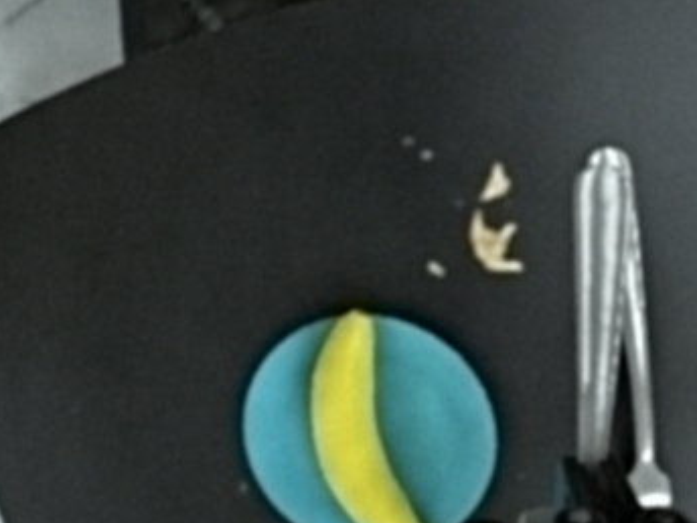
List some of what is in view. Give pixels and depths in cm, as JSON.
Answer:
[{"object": "yellow toy banana", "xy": [339, 359], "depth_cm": 20.2}]

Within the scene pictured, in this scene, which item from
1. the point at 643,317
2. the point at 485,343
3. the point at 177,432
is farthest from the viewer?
the point at 177,432

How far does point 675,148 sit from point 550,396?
0.344 ft

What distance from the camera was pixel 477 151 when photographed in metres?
0.208

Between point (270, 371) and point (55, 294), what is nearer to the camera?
point (270, 371)

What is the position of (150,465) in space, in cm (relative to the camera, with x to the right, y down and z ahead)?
(-9.3, 8.8, 25.1)

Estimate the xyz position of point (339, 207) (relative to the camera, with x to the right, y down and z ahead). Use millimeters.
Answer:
(-4, -20, 221)

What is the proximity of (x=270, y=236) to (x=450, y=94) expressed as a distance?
0.085 meters

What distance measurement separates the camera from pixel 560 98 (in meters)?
0.200

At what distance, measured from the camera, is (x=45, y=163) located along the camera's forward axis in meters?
0.248

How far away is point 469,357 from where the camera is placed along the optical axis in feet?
0.706

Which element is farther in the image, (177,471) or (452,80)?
(177,471)

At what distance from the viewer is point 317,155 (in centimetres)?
22.1

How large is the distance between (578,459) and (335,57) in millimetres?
162

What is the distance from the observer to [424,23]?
20.8 cm

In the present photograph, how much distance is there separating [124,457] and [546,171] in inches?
8.61

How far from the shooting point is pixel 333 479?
206 mm

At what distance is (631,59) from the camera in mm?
192
